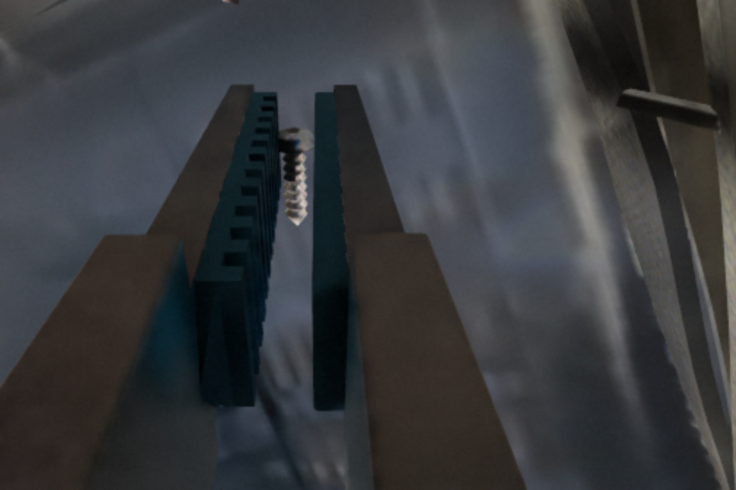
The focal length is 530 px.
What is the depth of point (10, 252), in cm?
14.9
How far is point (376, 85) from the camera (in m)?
0.107
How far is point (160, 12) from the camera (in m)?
0.119
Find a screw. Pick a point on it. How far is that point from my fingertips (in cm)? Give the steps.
Where the fingertips would meet: pixel (294, 136), depth ≈ 8.8 cm
Screw: pixel (296, 185), depth ≈ 8.9 cm
Forward = object depth − fingertip depth = 8.9 − 8.8 = 0.1 cm
Right of the fingertips ≈ 0.0 cm
Down from the fingertips ≈ 0.8 cm
Total distance = √(forward² + right² + down²) = √(0.1² + 0.0² + 0.8²) = 0.8 cm
